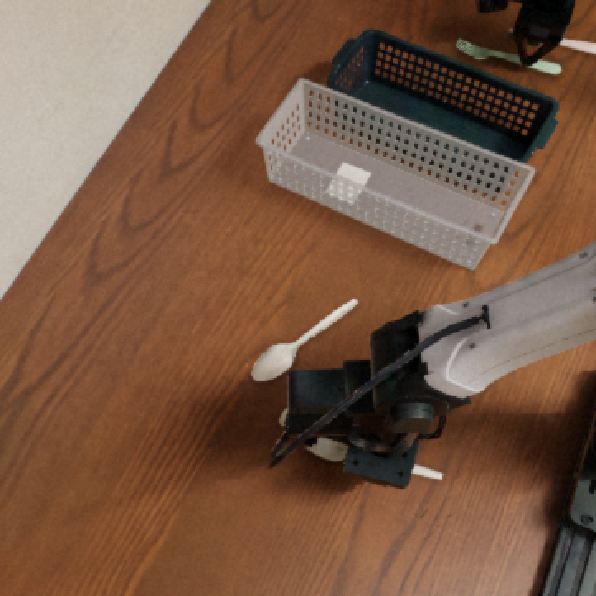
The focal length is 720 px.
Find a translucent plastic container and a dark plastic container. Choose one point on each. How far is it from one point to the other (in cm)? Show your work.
Translucent plastic container: at (436, 208), depth ≈ 98.3 cm
Dark plastic container: at (446, 119), depth ≈ 105.0 cm
Offset in the image plane ≈ 14.5 cm
Depth offset = 105.0 − 98.3 = 6.7 cm
Distance = √(offset in the image plane² + depth offset²) = √(14.5² + 6.7²) = 16.0 cm
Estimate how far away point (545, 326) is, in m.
0.477
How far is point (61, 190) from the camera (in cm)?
100.6
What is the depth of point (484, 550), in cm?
78.7
